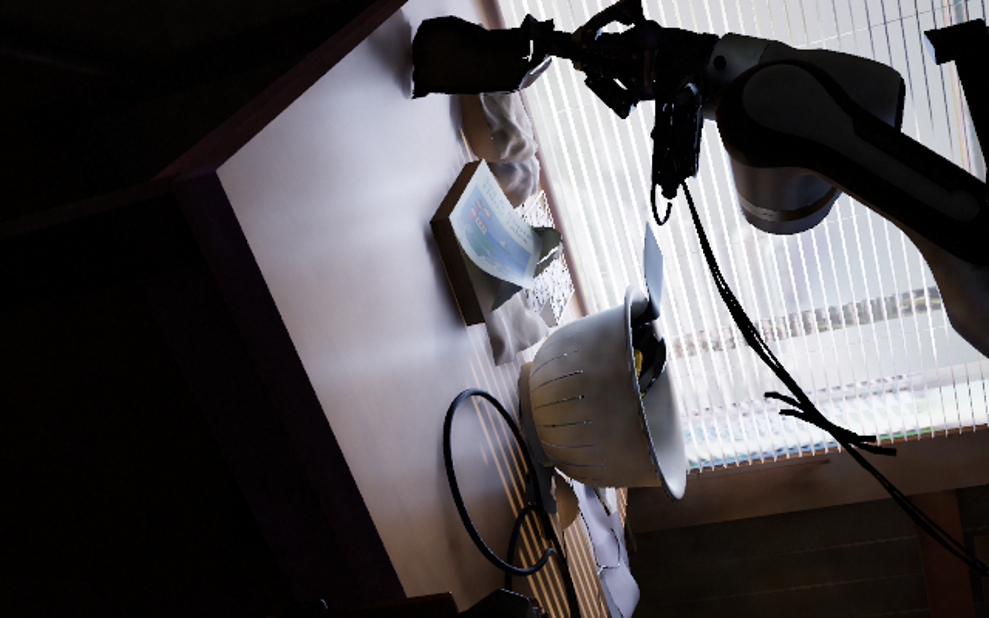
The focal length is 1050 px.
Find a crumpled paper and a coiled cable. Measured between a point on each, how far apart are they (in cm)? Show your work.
Crumpled paper: pixel (436, 45), depth ≈ 115.4 cm
Coiled cable: pixel (570, 595), depth ≈ 125.9 cm
Difference in the image plane ≈ 65.0 cm
Depth difference = 125.9 − 115.4 = 10.5 cm
Distance = √(difference in the image plane² + depth difference²) = √(65.0² + 10.5²) = 65.8 cm
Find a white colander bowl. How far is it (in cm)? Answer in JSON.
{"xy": [631, 436], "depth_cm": 117.6}
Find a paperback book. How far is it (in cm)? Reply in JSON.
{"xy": [481, 212], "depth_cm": 117.4}
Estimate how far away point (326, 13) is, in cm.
149.5
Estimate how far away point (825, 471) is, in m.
1.807
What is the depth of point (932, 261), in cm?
82.4
